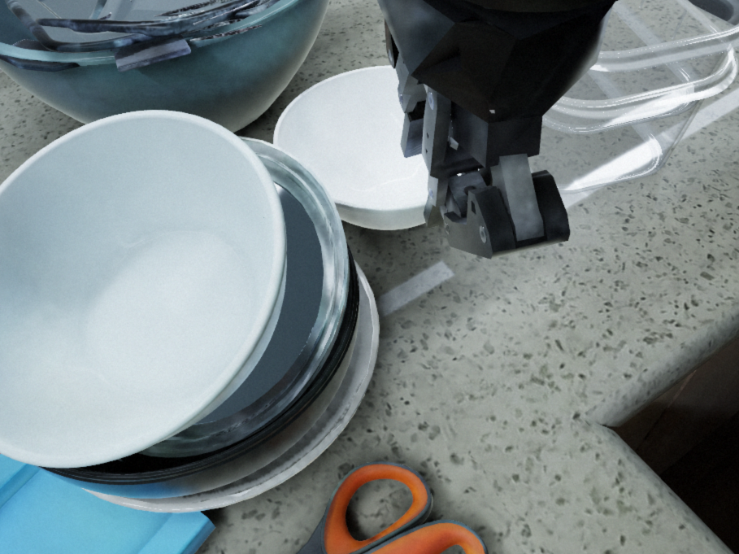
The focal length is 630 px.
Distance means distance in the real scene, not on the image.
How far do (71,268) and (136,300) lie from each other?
1.43 inches

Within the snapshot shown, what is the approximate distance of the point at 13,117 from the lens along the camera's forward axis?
487 mm

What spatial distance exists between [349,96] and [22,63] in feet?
0.613

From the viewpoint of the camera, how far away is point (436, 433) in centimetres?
31.3

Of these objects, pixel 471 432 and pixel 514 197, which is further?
pixel 471 432

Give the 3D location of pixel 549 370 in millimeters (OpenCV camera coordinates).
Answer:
(94, 49, 330)

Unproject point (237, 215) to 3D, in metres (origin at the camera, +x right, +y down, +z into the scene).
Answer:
(-0.061, -0.028, 0.290)

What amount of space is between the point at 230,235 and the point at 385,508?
0.146 metres

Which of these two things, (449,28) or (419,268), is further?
(419,268)

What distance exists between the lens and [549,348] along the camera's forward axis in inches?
13.32

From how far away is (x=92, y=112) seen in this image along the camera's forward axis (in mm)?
382

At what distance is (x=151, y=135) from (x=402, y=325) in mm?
163

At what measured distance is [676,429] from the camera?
0.737 meters

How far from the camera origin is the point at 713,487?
113.1 centimetres

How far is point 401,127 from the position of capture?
41.8 centimetres

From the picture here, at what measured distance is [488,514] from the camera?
0.944 ft

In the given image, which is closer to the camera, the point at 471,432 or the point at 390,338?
the point at 471,432
